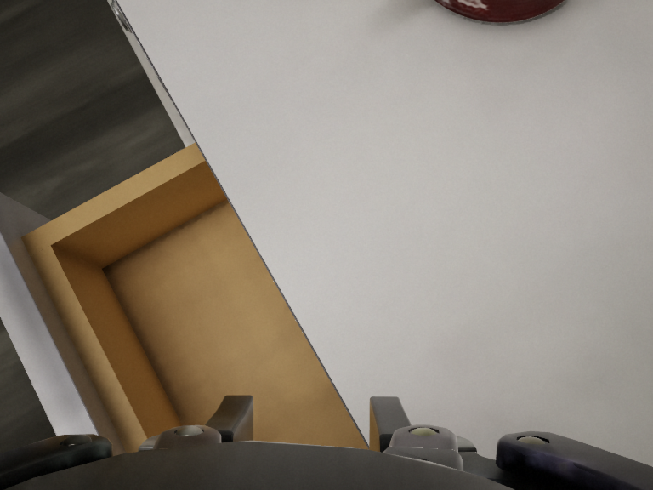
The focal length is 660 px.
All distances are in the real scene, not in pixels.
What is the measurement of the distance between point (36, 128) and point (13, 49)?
6.68 inches

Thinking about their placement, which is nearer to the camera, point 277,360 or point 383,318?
point 383,318

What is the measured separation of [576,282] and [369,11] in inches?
6.21

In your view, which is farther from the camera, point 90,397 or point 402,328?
point 90,397

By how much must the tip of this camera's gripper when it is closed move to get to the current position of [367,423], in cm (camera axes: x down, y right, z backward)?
(2.6, 2.1, -11.1)

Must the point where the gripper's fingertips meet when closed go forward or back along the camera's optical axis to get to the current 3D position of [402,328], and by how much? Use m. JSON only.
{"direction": "forward", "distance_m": 0.118}

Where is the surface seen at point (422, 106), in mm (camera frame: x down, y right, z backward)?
(-64, 44, -305)

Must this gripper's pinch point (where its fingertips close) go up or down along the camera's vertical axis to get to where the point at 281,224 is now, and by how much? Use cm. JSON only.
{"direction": "up", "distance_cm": 5.8}

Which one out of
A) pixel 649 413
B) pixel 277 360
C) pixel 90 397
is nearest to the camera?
pixel 649 413

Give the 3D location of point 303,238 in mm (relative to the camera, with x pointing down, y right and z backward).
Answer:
(-3, -10, -294)

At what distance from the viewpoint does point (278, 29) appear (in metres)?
0.314

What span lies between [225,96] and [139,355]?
0.196 m

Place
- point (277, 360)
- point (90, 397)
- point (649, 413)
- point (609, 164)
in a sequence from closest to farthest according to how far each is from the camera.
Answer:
1. point (649, 413)
2. point (609, 164)
3. point (90, 397)
4. point (277, 360)

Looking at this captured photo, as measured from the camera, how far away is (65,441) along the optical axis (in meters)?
0.115

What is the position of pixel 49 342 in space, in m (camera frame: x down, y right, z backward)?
(0.050, -0.141, -0.337)

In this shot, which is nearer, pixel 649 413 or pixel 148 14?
pixel 649 413

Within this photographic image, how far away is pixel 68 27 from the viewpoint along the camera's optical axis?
1.261 meters

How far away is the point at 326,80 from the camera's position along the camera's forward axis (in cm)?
30.8

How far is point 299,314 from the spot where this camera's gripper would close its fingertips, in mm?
122

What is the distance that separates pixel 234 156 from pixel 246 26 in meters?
0.065

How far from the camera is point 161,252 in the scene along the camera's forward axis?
0.454 metres

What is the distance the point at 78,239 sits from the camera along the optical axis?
386mm

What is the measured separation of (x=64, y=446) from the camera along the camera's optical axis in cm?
11.3

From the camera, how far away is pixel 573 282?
288 mm

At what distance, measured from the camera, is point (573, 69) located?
1.008 feet

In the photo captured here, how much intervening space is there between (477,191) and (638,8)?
4.72 inches

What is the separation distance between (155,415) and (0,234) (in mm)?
133
